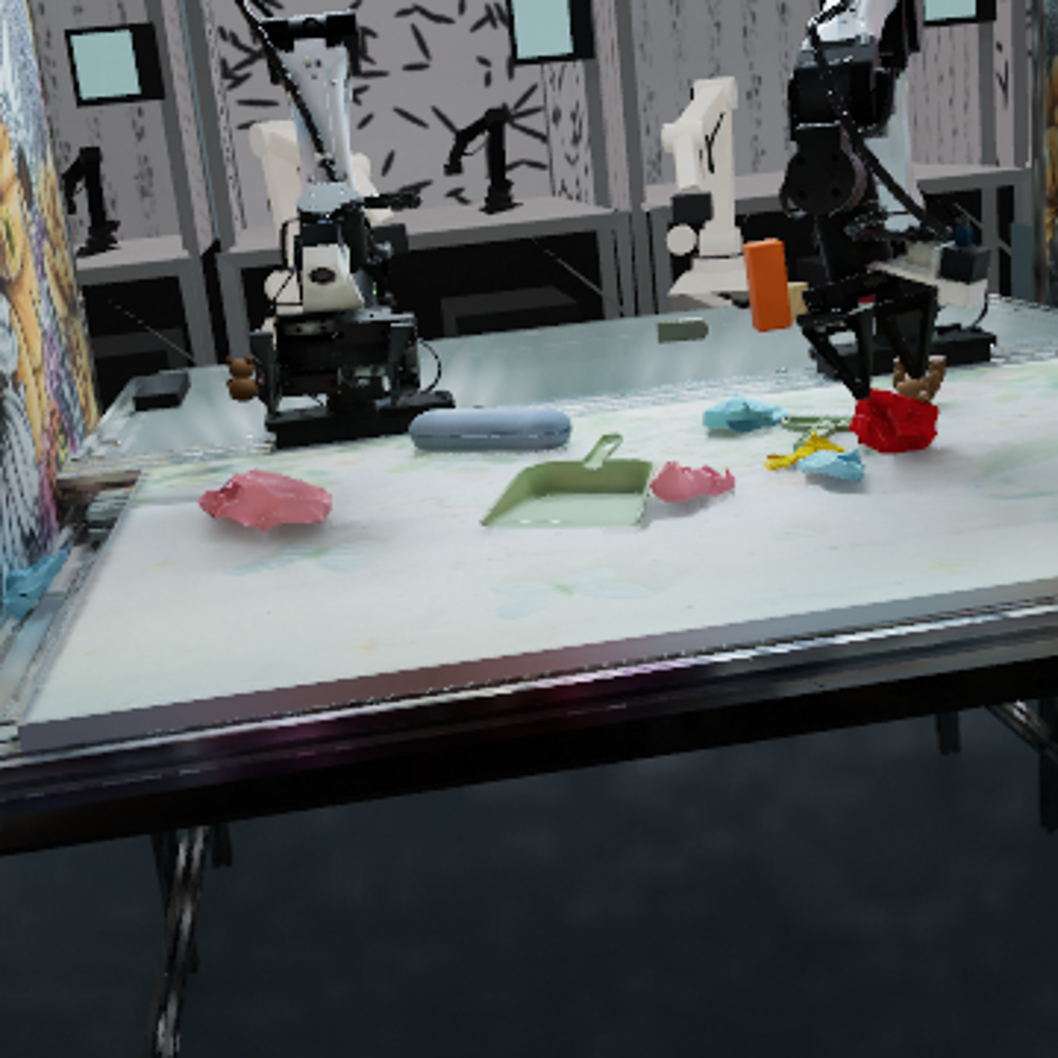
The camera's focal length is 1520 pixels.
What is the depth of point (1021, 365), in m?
1.636
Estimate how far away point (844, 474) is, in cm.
121.7
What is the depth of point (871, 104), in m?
1.248
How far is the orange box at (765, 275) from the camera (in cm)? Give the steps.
Actual size ≈ 11.4 cm
Opposite edges: (762, 241), (772, 328)
Apparent size = √((772 - 762)² + (328 - 241)²) = 88 px
Depth = focal length × actual size / apparent size = 1520 × 11.4 / 88 = 196.9 cm
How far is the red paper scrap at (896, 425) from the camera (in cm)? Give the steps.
Actual size ≈ 7.6 cm
Opposite edges: (852, 414), (937, 436)
Apparent size = √((937 - 852)² + (436 - 414)²) = 88 px
Depth = focal length × actual size / apparent size = 1520 × 7.6 / 88 = 131.3 cm
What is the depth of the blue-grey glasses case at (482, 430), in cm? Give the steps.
Actual size ≈ 16.5 cm
Opposite edges: (409, 430), (573, 430)
Apparent size = 573 - 409 = 164 px
Depth = focal length × actual size / apparent size = 1520 × 16.5 / 164 = 152.9 cm
